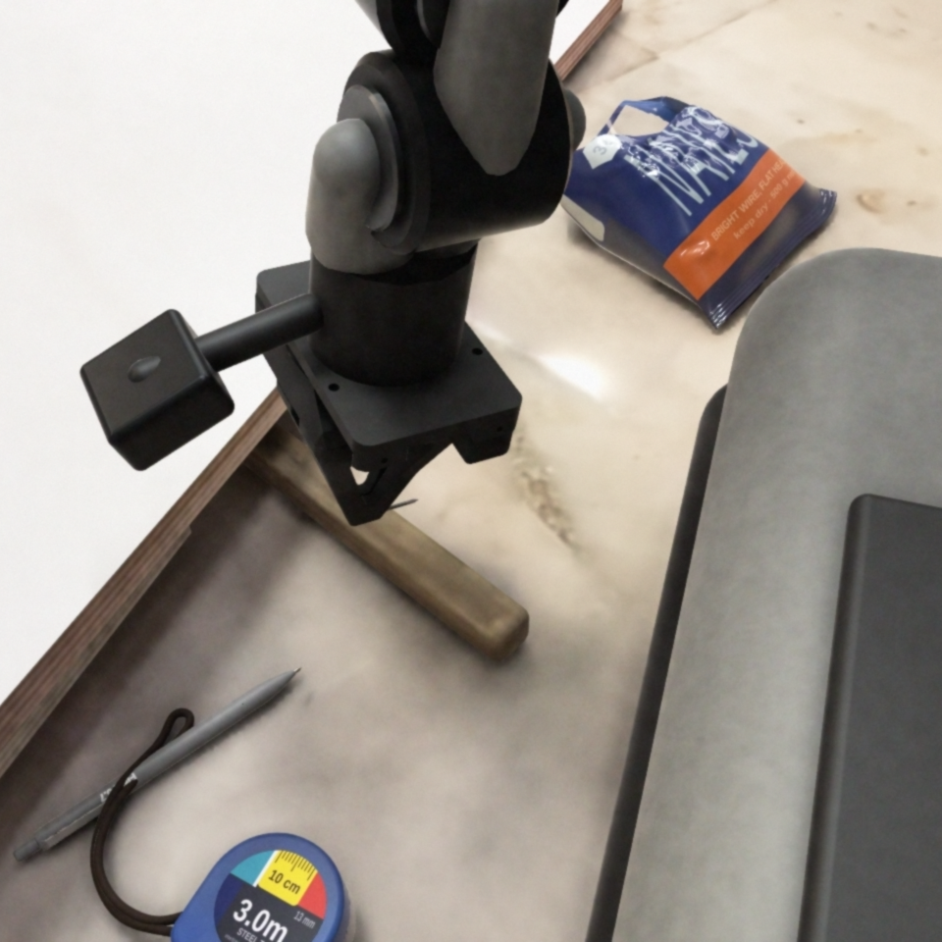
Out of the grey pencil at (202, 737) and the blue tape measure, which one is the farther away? The grey pencil.
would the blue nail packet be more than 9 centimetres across Yep.
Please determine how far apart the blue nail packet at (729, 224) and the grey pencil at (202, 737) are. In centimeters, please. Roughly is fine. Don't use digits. Forty centimetres.
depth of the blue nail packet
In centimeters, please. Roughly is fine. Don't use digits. Sixty-eight centimetres.
